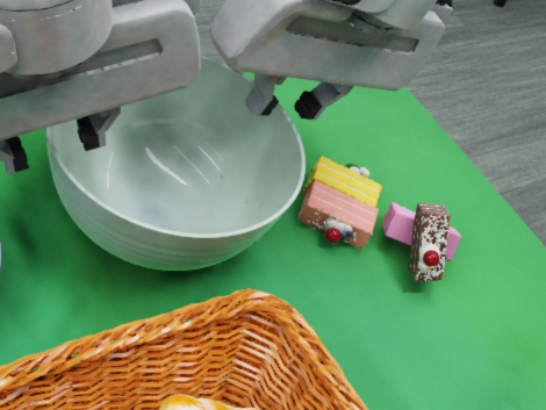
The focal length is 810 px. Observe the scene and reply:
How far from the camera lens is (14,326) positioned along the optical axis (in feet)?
1.87

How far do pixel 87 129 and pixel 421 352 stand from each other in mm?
327

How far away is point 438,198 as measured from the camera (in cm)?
81.0

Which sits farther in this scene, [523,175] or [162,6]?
[523,175]

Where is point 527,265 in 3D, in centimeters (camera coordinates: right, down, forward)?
(24.2, 5.7, 78.7)

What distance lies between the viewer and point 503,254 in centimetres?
78.6

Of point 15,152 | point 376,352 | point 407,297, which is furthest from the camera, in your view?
point 407,297

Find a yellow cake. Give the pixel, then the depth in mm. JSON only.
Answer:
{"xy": [337, 173], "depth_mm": 745}

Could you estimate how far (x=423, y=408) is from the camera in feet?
2.10

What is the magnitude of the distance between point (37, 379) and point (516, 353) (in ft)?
1.37

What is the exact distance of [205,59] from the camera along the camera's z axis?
67.3 centimetres

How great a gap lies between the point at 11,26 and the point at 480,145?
1.83 metres

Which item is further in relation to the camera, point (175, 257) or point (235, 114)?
point (235, 114)

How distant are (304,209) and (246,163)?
0.07 metres

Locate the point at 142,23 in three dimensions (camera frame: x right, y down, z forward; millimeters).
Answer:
(-77, -106, 472)

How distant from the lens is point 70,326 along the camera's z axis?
1.921 ft

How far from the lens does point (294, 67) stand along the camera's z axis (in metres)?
0.59

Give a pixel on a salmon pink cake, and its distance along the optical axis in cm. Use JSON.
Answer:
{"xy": [333, 205], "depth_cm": 71.7}

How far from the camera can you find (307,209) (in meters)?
0.71
